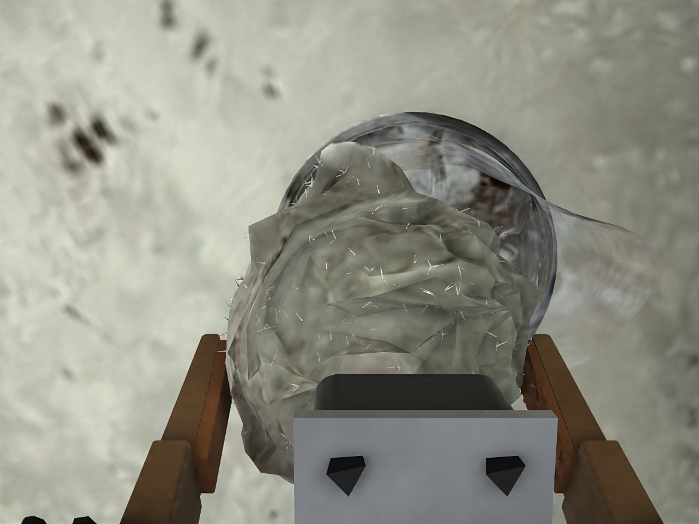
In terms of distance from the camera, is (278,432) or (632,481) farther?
(278,432)

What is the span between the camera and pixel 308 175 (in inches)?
8.53

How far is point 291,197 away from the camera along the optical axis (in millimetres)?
218

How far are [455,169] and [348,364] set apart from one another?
0.402 ft

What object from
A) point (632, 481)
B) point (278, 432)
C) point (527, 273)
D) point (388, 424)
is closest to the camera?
point (388, 424)

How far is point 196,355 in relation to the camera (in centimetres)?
14.8

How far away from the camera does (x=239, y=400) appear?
0.452 feet

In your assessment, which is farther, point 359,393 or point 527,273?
point 527,273

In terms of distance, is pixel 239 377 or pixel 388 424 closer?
pixel 388 424

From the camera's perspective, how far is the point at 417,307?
4.90 inches

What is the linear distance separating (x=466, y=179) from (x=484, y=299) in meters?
0.115

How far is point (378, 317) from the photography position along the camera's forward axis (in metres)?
0.131

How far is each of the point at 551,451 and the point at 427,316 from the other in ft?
0.187

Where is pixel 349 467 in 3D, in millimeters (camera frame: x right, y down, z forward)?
(0, 21, 65)

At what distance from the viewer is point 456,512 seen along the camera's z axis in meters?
0.068

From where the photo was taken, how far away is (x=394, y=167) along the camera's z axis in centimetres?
14.1

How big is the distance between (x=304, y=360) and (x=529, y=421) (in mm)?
73

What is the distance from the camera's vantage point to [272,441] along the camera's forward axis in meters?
0.139

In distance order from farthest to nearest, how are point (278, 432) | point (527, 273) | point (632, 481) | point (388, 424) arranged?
1. point (527, 273)
2. point (278, 432)
3. point (632, 481)
4. point (388, 424)

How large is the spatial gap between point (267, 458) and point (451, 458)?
0.268 ft

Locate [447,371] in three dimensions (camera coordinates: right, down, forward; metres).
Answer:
(0.019, 0.021, 0.124)

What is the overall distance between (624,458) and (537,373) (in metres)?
0.029

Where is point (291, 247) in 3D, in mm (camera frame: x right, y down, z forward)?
(-12, -3, 134)
